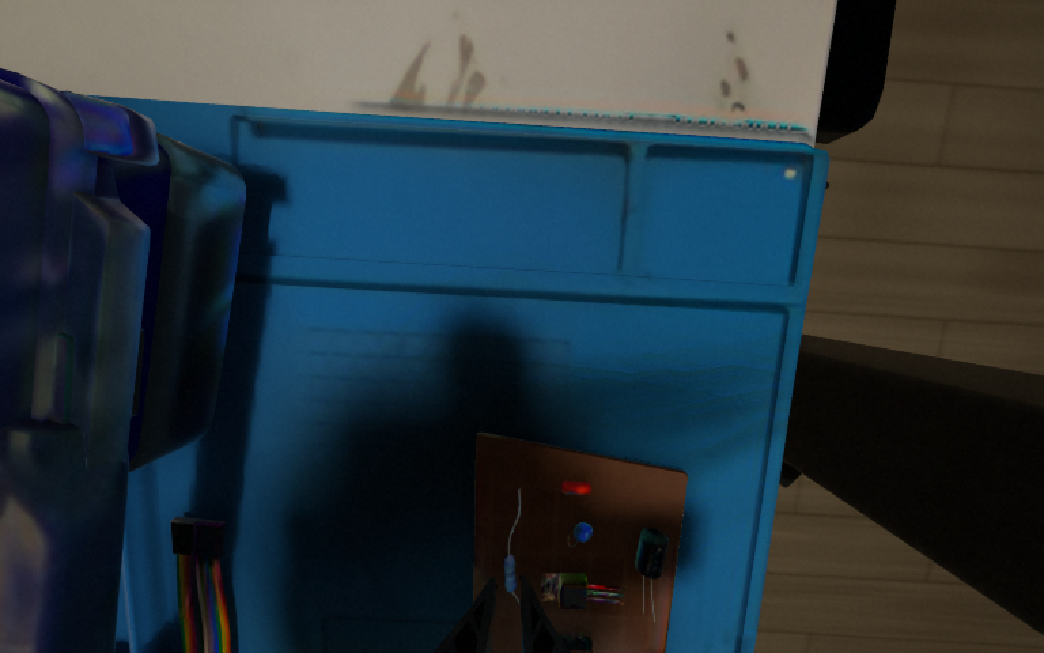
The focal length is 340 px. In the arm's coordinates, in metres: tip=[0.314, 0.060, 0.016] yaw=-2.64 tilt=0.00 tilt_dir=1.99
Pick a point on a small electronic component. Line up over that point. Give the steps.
Small electronic component: pixel (556, 588)
Spot straight below the gripper: (510, 572)
Gap right in the image: about 0.016 m
Gap up in the image: about -0.009 m
Image right, in the arm's axes = (cos(yaw), sin(yaw)) = (cos(-2.64), sin(-2.64)) = (-0.877, -0.481)
Image up, in the arm's axes = (-sin(yaw), cos(yaw)) = (0.481, -0.877)
Move = gap right * image right + gap up * image up = 0.016 * (-0.877, -0.481) + (-0.009) * (0.481, -0.877) = (-0.018, 0.000) m
Goal = tip + move = (0.314, 0.060) + (-0.018, 0.000) = (0.296, 0.060) m
Distance to move = sqrt((-0.018)^2 + 0.000^2) = 0.018 m
Already lined up (within 0.02 m)? 0.018 < 0.02, so yes
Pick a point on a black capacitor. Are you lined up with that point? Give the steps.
Black capacitor: pixel (655, 544)
Spot straight below the gripper: (510, 572)
Gap right in the image: about 0.048 m
Gap up in the image: about 0.013 m
Image right, in the arm's axes = (cos(yaw), sin(yaw)) = (cos(-2.64), sin(-2.64)) = (-0.877, -0.481)
Image up, in the arm's axes = (-sin(yaw), cos(yaw)) = (0.481, -0.877)
Move = gap right * image right + gap up * image up = 0.048 * (-0.877, -0.481) + 0.013 * (0.481, -0.877) = (-0.036, -0.034) m
Goal = tip + move = (0.314, 0.060) + (-0.036, -0.034) = (0.278, 0.026) m
Distance to move = sqrt((-0.036)^2 + (-0.034)^2) = 0.050 m
Lined up (within 0.02 m)? 0.050 >= 0.02, so no
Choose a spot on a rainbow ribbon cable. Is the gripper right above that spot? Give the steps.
Rainbow ribbon cable: pixel (192, 542)
Spot straight below the gripper: (510, 572)
Gap right in the image: about -0.109 m
Gap up in the image: about 0.009 m
Image right, in the arm's axes = (cos(yaw), sin(yaw)) = (cos(-2.64), sin(-2.64)) = (-0.877, -0.481)
Image up, in the arm's axes = (-sin(yaw), cos(yaw)) = (0.481, -0.877)
Move = gap right * image right + gap up * image up = -0.109 * (-0.877, -0.481) + 0.009 * (0.481, -0.877) = (0.100, 0.045) m
Goal = tip + move = (0.314, 0.060) + (0.100, 0.045) = (0.414, 0.105) m
Distance to move = sqrt(0.100^2 + 0.045^2) = 0.110 m
Lined up (within 0.02 m)? 0.110 >= 0.02, so no
